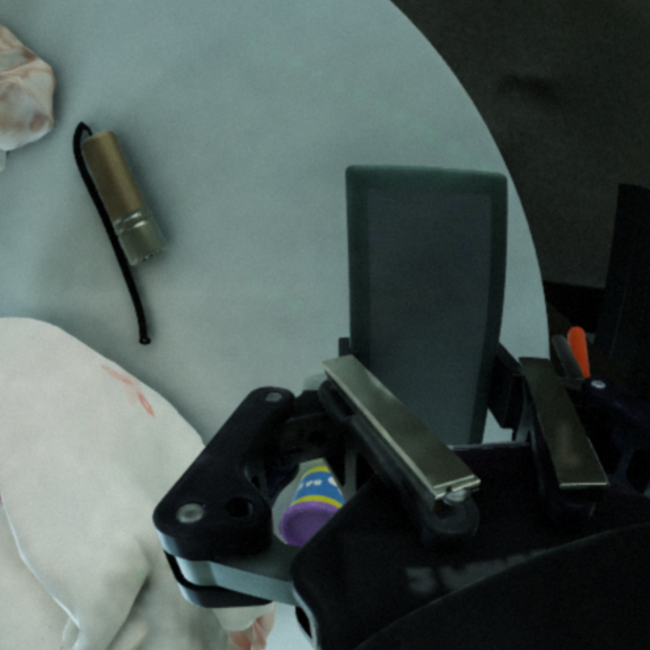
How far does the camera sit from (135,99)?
0.774ft

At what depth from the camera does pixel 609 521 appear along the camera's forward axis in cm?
6.7

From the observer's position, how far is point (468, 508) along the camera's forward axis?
7.1 centimetres

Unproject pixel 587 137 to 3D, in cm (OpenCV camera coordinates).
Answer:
(63.0, -45.9, 83.4)

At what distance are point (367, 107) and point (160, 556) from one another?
0.799 feet

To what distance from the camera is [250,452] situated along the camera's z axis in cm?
9.4

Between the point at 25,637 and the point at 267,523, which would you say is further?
the point at 25,637

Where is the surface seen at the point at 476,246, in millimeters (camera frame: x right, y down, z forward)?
(48, -26, 131)

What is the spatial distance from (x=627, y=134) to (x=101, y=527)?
1.21 m

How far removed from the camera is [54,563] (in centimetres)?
10.1

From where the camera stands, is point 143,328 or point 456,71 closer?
point 143,328

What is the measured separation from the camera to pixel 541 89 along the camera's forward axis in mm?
813

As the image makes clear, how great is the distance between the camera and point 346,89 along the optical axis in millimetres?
226

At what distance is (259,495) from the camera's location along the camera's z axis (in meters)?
0.08

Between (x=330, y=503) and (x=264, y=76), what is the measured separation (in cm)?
27.4

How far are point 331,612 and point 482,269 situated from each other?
11.1cm

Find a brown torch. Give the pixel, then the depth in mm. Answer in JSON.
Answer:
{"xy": [145, 231], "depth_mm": 242}
